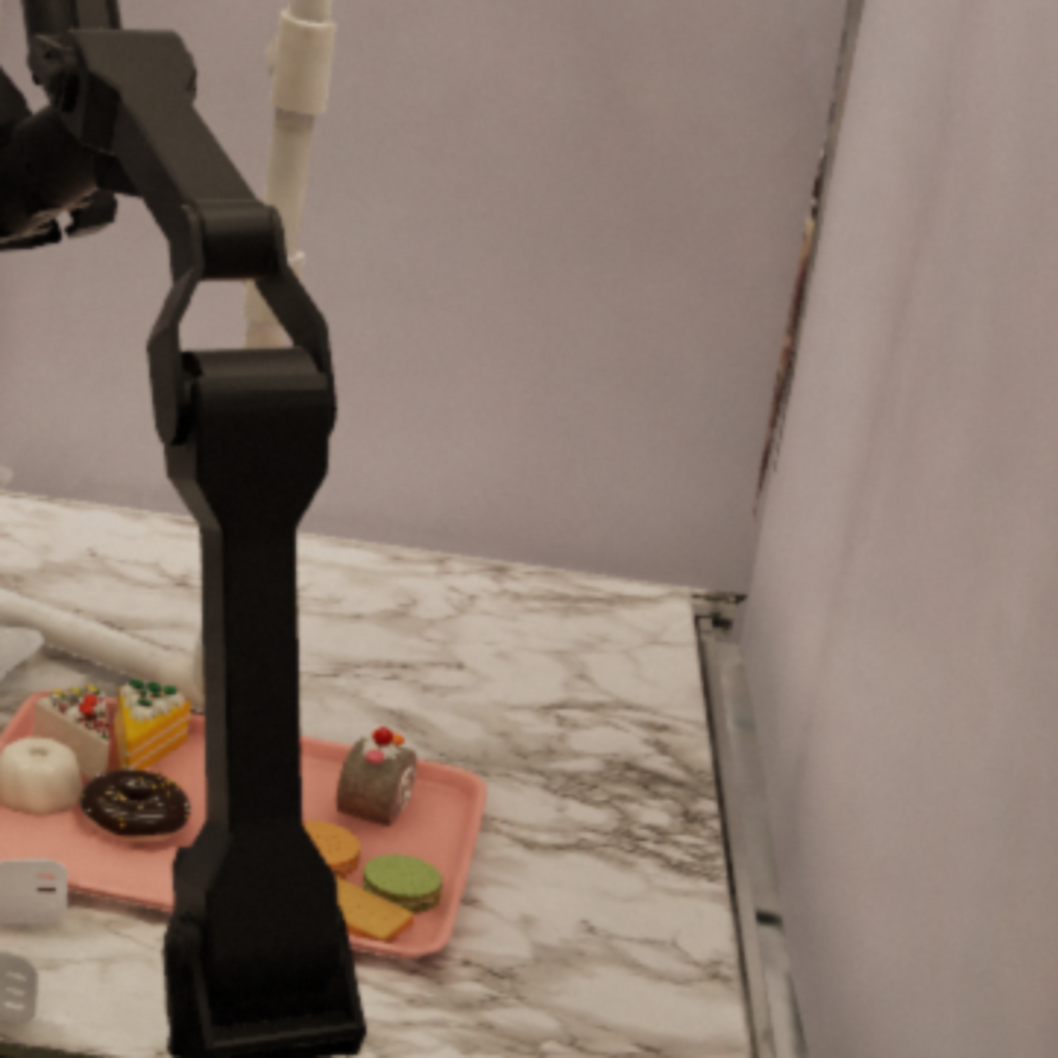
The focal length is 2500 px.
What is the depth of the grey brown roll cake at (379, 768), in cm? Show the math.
True size ≈ 5.7 cm
Edges: (363, 820), (392, 732)
Size in pixels = √((392 - 363)² + (820 - 732)²) = 93 px
Distance = focal length × true size / size in pixels = 2500 × 5.7 / 93 = 153.2 cm
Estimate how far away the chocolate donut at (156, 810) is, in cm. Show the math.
True size ≈ 6.7 cm
Edges: (79, 804), (190, 804)
Size in pixels = 190 - 79 = 111 px
Distance = focal length × true size / size in pixels = 2500 × 6.7 / 111 = 150.9 cm
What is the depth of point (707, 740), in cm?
171.9
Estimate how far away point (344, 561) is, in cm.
193.8
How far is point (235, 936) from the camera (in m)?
1.20
